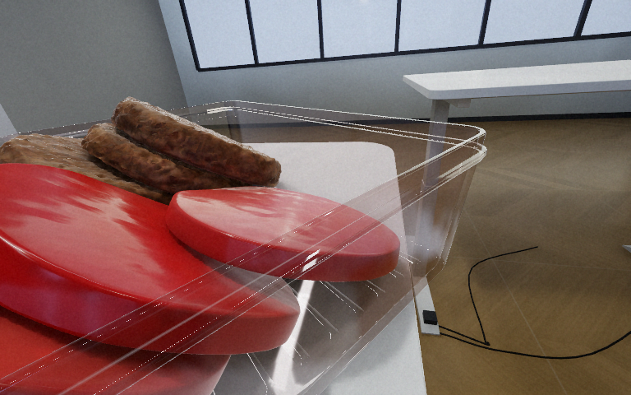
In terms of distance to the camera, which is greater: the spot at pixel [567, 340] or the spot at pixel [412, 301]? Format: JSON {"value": "spot at pixel [567, 340]"}
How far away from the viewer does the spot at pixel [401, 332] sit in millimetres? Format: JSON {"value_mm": 81}
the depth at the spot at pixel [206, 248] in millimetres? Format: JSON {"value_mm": 64}
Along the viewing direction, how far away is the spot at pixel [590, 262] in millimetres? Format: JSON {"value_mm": 1209}
